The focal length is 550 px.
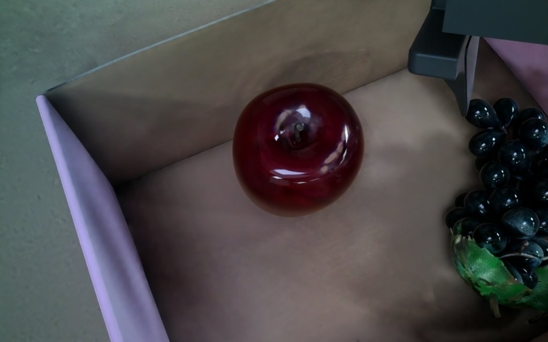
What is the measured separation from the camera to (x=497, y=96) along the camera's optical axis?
1.306 ft

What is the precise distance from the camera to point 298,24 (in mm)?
324

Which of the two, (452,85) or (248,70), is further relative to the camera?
(248,70)

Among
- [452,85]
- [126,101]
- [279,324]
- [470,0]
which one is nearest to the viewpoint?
[470,0]

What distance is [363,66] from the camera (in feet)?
1.263

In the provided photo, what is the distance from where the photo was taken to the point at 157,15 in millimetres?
449

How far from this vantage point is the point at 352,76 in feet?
1.279

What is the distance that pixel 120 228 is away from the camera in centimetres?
32.7

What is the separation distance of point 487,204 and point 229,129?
17.2cm

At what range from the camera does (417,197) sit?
1.203ft

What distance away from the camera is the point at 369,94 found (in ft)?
1.327

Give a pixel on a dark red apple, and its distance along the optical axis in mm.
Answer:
(286, 125), 305 mm

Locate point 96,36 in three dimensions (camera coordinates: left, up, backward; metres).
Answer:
(0.142, 0.108, -0.442)

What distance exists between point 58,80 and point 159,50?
6.70 inches

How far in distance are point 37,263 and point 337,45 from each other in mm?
241

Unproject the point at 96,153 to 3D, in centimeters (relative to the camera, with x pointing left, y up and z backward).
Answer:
(10.9, 1.1, -33.7)

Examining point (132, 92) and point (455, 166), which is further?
point (455, 166)

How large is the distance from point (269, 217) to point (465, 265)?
126 mm
